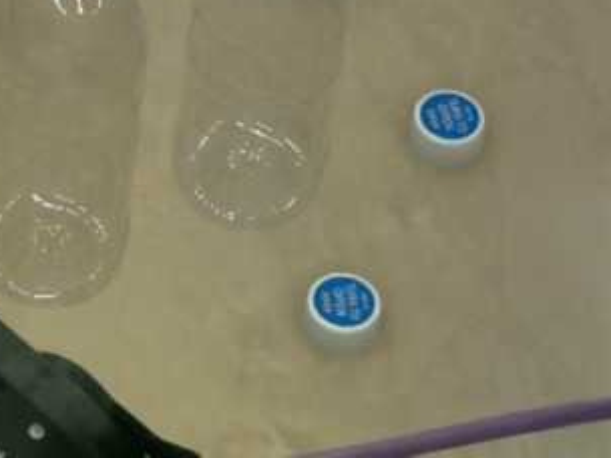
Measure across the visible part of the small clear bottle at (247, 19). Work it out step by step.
Actual size ≈ 6.3 cm
Endpoints: (187, 11), (349, 34)
Size in the image = √((349 - 187)² + (34 - 11)²) = 164 px
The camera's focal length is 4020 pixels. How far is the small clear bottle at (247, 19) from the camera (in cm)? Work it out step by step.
Depth = focal length · actual size / size in the image = 4020 · 6.3 / 164 = 154.4 cm
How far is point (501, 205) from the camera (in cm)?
165.1
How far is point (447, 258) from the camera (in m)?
1.633
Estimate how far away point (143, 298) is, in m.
1.614
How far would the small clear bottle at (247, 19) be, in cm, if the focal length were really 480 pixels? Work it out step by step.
Depth = focal length · actual size / size in the image = 480 · 6.3 / 164 = 18.4 cm
